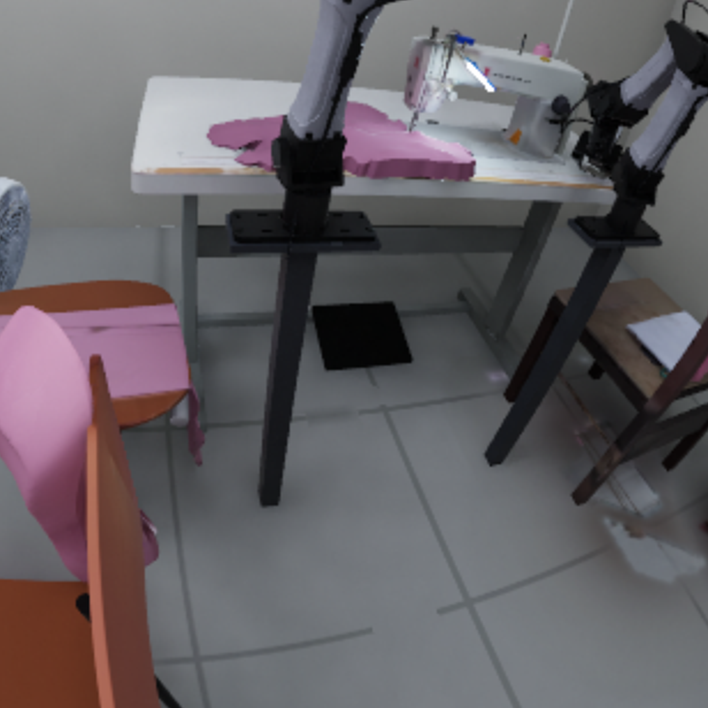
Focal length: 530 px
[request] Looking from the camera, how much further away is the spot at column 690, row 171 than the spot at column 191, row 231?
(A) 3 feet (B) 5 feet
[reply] A
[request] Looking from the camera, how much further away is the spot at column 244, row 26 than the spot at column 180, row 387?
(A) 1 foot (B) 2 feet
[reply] B
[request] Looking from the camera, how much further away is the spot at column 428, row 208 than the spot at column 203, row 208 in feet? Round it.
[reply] 1 foot.
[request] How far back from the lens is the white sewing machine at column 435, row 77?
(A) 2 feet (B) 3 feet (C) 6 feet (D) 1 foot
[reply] B
